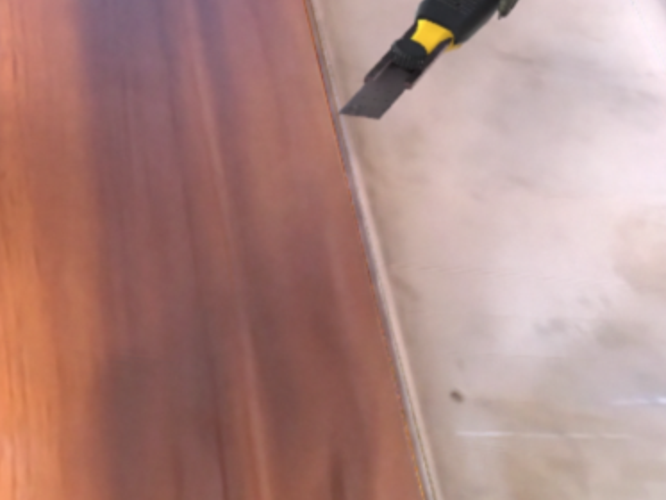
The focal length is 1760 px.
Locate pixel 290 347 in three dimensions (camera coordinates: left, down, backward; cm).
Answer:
(1.9, 4.2, -76.6)

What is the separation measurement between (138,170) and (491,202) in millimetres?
180

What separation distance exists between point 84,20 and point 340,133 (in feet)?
0.498

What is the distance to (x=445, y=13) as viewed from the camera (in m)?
0.927

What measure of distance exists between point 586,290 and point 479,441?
0.126 meters

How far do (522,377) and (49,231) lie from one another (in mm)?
224

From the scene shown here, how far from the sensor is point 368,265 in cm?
82.4

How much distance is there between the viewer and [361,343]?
777 mm

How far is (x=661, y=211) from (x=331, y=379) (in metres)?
0.239

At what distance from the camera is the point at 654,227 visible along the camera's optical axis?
2.932ft

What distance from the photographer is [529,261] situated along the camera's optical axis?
2.807 ft

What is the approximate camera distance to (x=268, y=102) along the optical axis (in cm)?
90.6

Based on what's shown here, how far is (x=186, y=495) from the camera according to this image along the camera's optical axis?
0.689 m

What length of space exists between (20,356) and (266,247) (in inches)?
5.45

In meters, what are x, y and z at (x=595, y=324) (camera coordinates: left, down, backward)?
(-0.124, 0.035, -0.828)

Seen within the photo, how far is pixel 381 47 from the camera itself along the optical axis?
980mm

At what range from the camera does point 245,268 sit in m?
0.802

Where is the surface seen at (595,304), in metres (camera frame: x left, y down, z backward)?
(-0.125, 0.026, -0.839)
